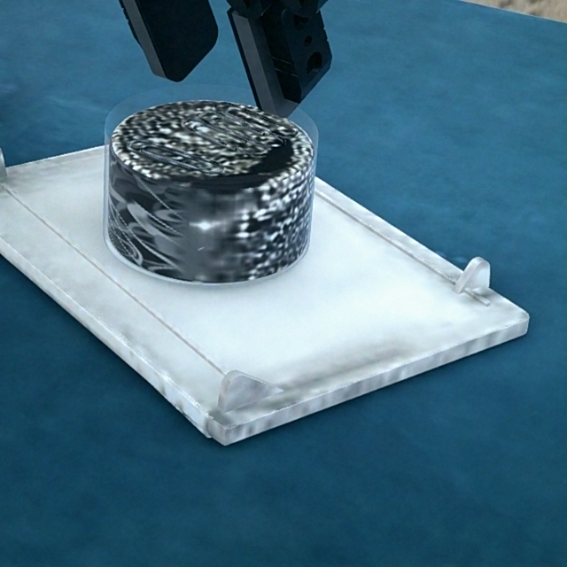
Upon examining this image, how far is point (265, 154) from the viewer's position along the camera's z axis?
1.492 ft

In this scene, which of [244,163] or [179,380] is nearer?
[179,380]

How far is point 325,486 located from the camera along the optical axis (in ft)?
1.282

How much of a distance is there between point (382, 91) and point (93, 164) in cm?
12.2

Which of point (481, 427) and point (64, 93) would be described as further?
point (64, 93)

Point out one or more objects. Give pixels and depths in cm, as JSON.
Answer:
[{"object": "white flat rectangular slab", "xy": [337, 323], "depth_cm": 44.1}]

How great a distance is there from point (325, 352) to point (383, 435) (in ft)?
0.100

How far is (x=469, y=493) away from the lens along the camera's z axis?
39.2 centimetres

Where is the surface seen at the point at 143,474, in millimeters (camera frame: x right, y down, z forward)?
(-32, 44, 390)

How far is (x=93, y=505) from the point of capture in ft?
1.244

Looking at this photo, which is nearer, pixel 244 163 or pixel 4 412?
pixel 4 412

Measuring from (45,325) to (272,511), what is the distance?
0.308ft

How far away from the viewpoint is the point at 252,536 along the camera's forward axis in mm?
374

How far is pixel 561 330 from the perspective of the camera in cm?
45.8

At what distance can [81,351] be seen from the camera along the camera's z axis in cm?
43.3

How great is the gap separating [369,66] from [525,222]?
0.392 feet

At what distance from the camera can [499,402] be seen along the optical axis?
0.425 m

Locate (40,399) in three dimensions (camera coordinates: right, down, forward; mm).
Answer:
(-59, 28, 413)
